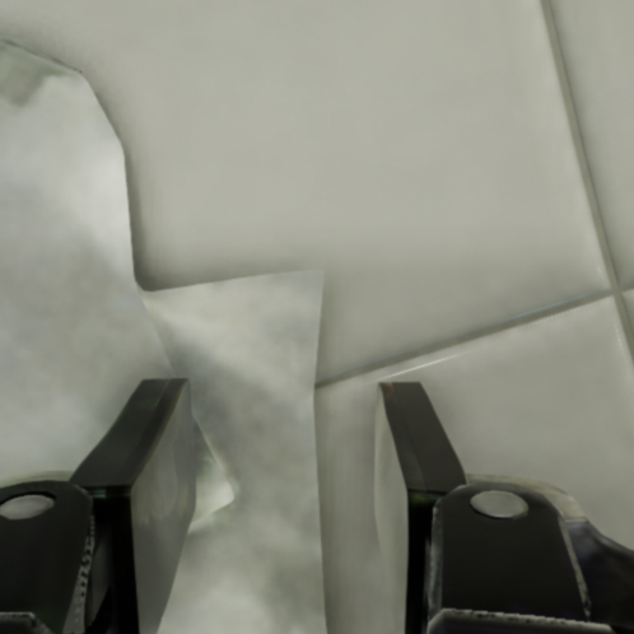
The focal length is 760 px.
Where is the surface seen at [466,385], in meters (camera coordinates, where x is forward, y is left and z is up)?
(0.124, -0.025, -0.011)

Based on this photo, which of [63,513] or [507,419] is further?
[507,419]

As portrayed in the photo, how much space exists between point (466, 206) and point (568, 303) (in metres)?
0.024

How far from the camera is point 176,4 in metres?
0.110

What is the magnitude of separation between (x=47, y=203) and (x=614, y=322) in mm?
90

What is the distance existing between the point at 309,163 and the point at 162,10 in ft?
0.101

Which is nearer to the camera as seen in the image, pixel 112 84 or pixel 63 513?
pixel 63 513

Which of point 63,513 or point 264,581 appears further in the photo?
point 264,581

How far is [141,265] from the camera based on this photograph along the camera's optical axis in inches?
4.70

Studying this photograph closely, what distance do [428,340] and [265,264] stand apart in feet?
0.096

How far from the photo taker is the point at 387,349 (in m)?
0.123

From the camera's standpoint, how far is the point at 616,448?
12.7 centimetres

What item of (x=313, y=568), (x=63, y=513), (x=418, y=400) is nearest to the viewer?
(x=63, y=513)

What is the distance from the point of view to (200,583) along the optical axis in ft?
0.419

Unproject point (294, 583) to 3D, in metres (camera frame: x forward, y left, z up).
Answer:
(0.128, 0.004, -0.045)

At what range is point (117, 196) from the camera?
0.111 m

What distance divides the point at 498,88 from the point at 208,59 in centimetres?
4.3

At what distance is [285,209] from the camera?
0.385 ft

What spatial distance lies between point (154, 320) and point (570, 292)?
0.066m

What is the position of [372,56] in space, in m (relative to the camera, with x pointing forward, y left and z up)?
(0.112, -0.008, 0.039)

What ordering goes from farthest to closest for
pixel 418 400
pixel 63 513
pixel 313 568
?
1. pixel 313 568
2. pixel 418 400
3. pixel 63 513

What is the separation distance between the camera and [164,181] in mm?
116

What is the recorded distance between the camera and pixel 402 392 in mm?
106
